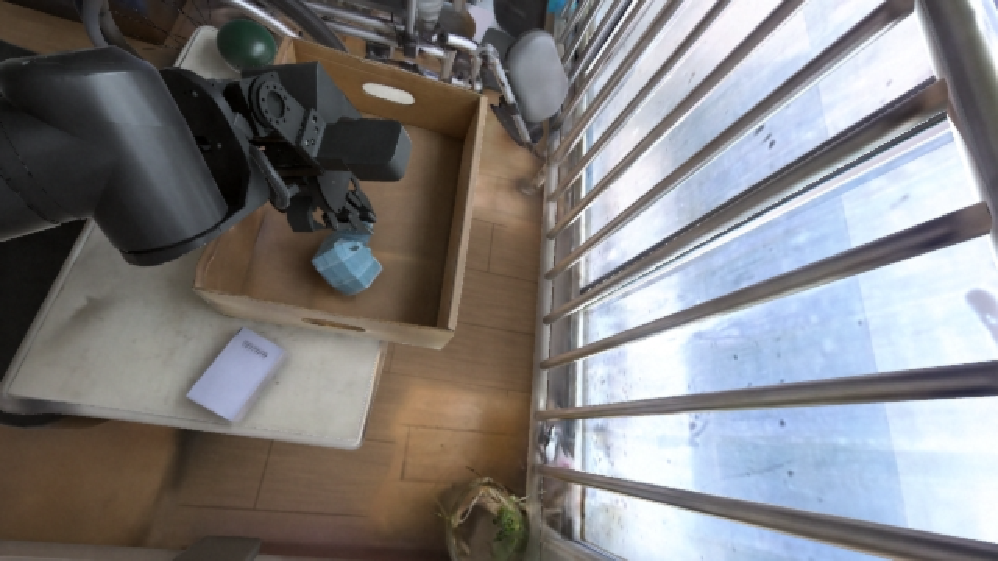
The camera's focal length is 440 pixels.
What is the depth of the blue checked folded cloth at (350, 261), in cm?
57.5
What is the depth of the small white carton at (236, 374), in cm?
48.7
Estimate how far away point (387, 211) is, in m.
0.632
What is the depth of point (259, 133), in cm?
34.3
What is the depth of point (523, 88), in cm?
101.8
